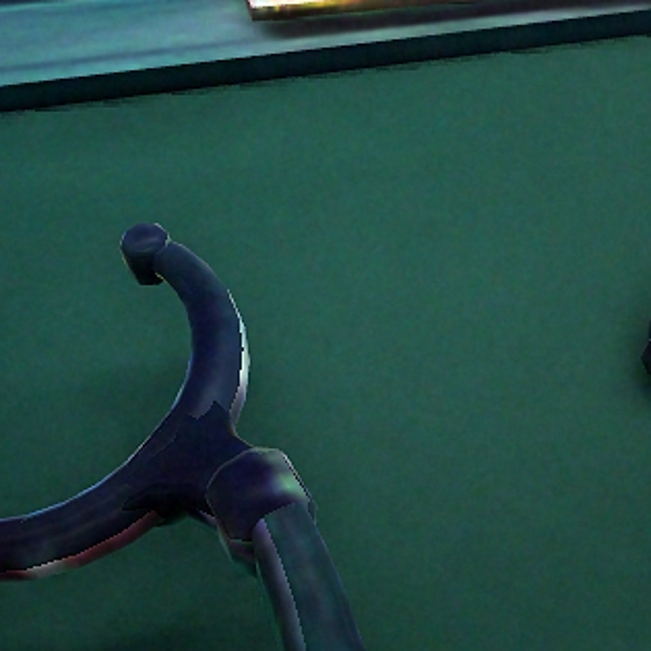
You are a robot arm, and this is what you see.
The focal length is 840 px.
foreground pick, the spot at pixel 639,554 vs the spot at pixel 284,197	spot at pixel 639,554
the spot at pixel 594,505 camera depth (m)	0.170
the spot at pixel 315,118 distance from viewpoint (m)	0.236
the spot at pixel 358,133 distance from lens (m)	0.233
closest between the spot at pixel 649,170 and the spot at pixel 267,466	spot at pixel 267,466
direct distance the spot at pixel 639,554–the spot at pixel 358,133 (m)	0.128
